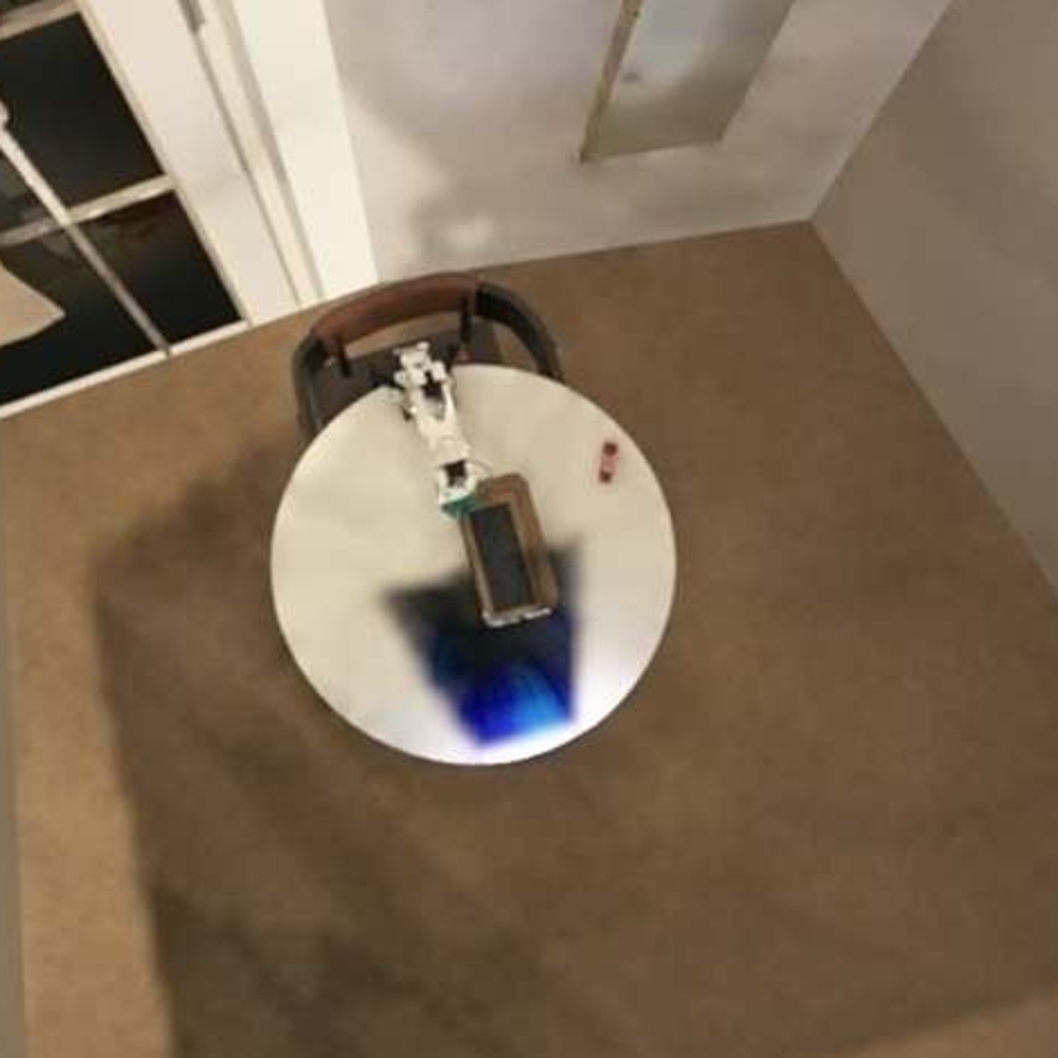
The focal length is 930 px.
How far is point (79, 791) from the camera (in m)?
2.409
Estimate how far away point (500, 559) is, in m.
1.689
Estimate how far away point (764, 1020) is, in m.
2.295
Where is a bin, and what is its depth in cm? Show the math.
Position in the image: (505, 566)
Edge pixels: (468, 558), (544, 538)
Span in pixels = sqrt((544 - 468)^2 + (558 - 538)^2) = 79 px
Real span: about 14.7 cm
Depth = focal length * real span / span in pixels = 930 * 14.7 / 79 = 173.1 cm
